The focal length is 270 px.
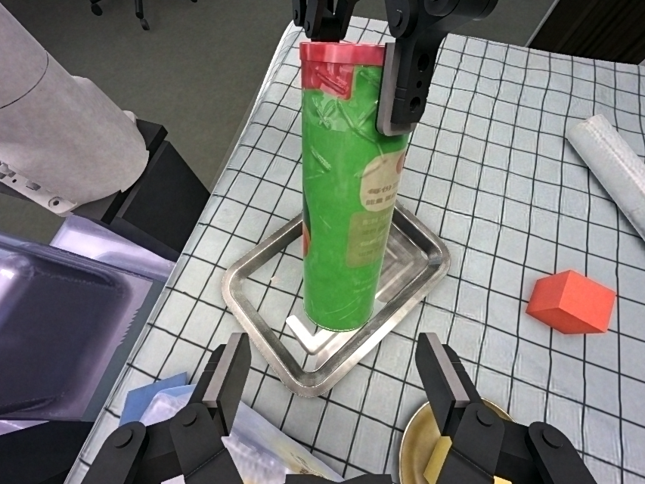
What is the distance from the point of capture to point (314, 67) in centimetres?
13.2

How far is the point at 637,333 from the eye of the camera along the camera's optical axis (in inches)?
12.43

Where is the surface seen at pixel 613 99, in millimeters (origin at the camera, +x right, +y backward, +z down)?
(485, -441, -238)

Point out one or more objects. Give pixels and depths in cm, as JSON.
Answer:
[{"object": "green can", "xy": [357, 209], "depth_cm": 16.4}, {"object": "red-orange block", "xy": [590, 311], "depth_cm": 27.6}, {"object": "metal tray", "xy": [410, 279], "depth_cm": 34.2}]

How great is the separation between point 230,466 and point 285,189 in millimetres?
345

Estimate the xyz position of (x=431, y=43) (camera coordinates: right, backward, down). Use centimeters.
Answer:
(4.5, -11.0, -8.2)

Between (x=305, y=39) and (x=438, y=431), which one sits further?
(x=305, y=39)

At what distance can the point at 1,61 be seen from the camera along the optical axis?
24.3 cm

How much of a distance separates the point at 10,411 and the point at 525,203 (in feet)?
2.501

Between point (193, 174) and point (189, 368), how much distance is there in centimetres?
34.9

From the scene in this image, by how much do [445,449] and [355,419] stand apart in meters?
0.090

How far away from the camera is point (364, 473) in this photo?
27.4cm

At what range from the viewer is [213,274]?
0.347 metres

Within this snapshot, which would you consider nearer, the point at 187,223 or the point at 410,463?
the point at 410,463

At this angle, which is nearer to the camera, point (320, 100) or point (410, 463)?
point (320, 100)

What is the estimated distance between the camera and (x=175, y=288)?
0.343 metres

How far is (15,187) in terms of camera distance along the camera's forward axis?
0.385 metres

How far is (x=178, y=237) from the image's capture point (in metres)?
0.520
